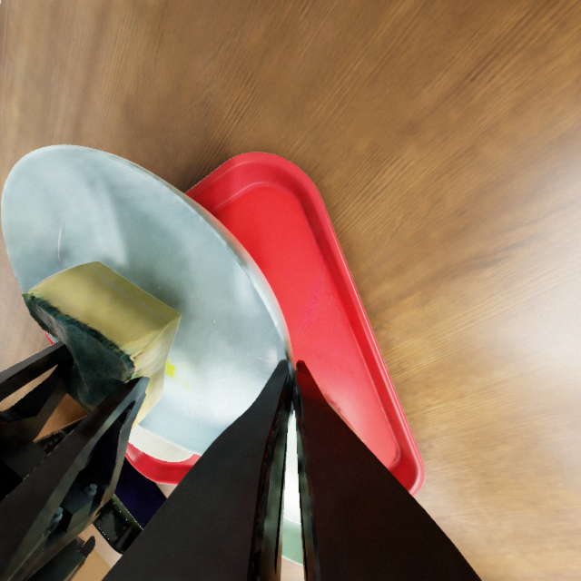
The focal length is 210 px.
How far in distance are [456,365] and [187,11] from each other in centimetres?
29.8

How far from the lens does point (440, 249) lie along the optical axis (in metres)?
0.128

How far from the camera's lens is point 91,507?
0.342 ft

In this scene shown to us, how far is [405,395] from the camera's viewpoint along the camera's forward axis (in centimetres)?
16.3

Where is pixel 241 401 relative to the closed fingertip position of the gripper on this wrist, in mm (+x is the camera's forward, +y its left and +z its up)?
(38, 33, -35)

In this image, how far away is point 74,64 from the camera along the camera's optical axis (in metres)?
0.171

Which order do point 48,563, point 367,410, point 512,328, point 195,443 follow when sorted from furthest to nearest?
point 367,410 > point 195,443 > point 512,328 > point 48,563

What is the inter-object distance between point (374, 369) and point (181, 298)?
0.139 m

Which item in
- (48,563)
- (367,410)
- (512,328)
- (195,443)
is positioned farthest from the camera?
(367,410)

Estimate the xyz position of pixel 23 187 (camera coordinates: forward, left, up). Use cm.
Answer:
(9.5, 12.3, 4.8)

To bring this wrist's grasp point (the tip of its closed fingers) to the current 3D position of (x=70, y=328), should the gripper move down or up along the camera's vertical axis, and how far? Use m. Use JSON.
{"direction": "up", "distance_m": 0.023}

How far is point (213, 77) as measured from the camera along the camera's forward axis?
0.461ft

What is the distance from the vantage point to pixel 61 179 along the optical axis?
0.311ft

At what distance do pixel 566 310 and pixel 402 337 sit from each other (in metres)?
0.085

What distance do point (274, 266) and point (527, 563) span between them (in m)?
0.323

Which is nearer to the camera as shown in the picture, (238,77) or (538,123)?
(538,123)

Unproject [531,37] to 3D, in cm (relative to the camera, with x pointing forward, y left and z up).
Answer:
(9.4, -11.0, 11.5)

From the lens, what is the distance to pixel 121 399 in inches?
4.02

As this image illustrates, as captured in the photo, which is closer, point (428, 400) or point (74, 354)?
point (74, 354)

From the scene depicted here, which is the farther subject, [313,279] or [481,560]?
[481,560]

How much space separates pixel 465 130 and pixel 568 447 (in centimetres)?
21.2

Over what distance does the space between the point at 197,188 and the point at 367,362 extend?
0.181 meters

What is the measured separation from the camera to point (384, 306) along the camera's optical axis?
14.8 centimetres

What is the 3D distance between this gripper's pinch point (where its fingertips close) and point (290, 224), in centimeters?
10.1

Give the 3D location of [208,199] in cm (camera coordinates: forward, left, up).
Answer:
(15.5, 6.2, 6.9)

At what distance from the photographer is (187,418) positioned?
162 mm

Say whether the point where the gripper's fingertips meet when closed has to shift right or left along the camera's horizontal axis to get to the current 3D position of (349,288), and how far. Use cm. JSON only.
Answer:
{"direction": "right", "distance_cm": 3.7}
